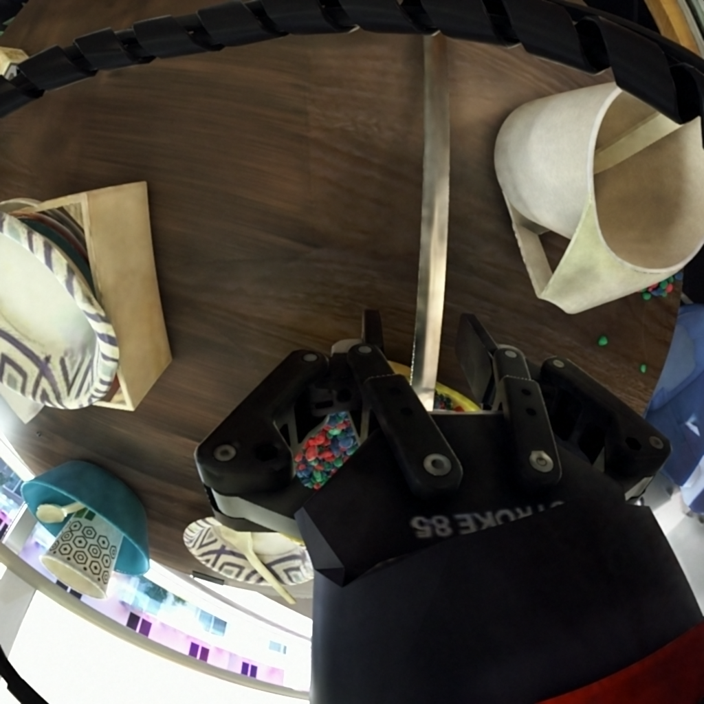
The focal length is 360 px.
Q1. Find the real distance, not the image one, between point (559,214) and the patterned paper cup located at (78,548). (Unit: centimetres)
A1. 47 centimetres.

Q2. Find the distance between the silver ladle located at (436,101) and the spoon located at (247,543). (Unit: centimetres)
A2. 43 centimetres.

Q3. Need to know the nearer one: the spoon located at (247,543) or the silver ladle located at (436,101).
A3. The silver ladle.

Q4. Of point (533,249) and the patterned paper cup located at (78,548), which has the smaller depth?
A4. Point (533,249).

